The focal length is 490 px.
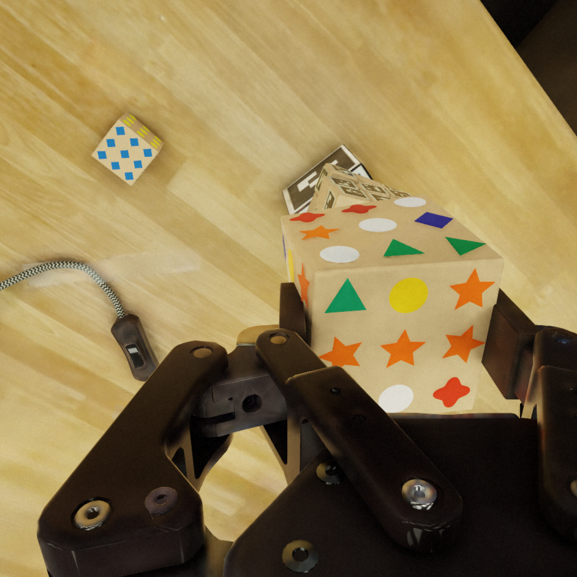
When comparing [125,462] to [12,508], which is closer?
[125,462]

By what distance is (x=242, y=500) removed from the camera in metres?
0.515

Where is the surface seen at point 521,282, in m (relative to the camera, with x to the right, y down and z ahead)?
(0.203, -0.005, 0.420)

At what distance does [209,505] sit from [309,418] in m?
0.475

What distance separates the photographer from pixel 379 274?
135mm

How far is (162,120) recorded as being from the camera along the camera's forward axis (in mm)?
328

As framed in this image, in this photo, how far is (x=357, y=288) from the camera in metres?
0.136

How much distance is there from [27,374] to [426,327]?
379 millimetres

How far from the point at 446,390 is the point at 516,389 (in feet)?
0.091

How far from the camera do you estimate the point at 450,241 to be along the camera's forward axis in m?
0.147

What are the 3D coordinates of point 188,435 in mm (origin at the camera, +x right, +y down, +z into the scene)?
(-21, 31, 101)

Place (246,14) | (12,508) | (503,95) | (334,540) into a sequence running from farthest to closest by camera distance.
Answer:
(12,508) → (503,95) → (246,14) → (334,540)

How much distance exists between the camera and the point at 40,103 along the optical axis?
1.038 feet

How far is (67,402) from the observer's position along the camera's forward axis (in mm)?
431

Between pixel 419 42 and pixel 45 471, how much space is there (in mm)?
488

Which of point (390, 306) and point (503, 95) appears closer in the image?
point (390, 306)

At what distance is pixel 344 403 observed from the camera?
9.1cm
